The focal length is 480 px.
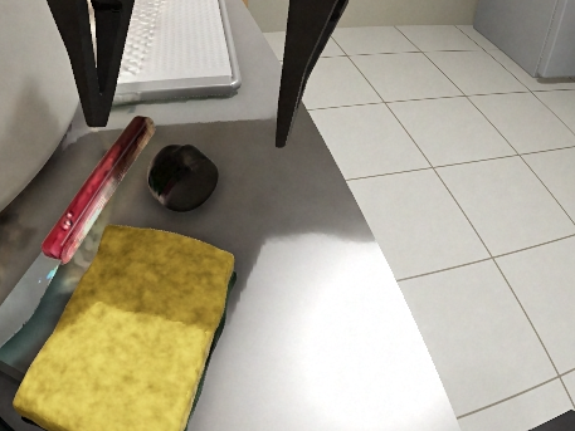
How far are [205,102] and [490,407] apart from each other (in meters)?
1.019

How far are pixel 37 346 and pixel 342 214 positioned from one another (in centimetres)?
16.5

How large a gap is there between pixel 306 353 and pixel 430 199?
4.478ft

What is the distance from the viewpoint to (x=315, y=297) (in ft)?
0.719

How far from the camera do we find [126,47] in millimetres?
364

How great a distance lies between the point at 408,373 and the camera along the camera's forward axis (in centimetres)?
19.5

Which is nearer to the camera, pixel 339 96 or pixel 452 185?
pixel 452 185

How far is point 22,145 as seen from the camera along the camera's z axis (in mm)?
233

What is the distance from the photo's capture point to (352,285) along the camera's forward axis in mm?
225

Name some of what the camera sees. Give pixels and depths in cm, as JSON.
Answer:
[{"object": "dark oval disc", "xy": [175, 185], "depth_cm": 24.6}, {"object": "red handled utensil", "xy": [87, 200], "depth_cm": 23.2}]

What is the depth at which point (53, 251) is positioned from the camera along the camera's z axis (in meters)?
0.210

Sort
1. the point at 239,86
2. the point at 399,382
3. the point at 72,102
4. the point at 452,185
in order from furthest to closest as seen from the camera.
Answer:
the point at 452,185 > the point at 239,86 > the point at 72,102 > the point at 399,382

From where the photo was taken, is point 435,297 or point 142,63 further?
point 435,297

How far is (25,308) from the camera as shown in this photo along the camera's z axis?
191mm

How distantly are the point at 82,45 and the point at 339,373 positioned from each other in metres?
0.170

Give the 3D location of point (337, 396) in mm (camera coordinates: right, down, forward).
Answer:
(22, 73, 186)

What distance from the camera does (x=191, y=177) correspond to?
0.255 m

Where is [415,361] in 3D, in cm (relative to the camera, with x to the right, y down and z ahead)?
(5.7, 6.2, 19.9)
